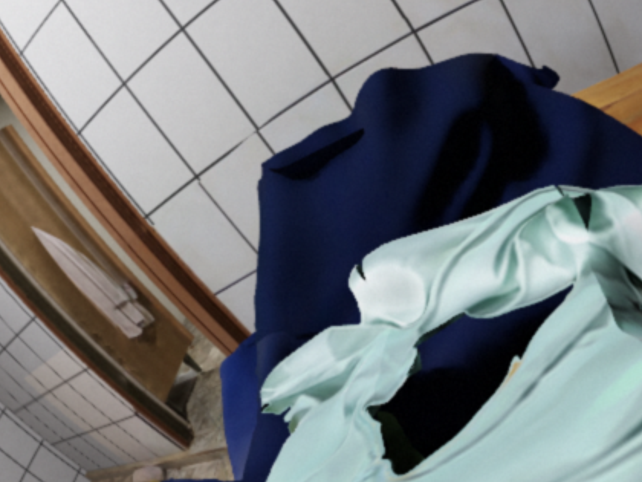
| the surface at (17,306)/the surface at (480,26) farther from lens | surface at (17,306) |
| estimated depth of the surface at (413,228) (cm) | 31.7 |
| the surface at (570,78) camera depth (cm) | 83.1 |
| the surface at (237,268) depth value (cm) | 120.5 |
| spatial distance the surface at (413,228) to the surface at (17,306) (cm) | 178.0 |
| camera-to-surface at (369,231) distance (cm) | 32.7 |
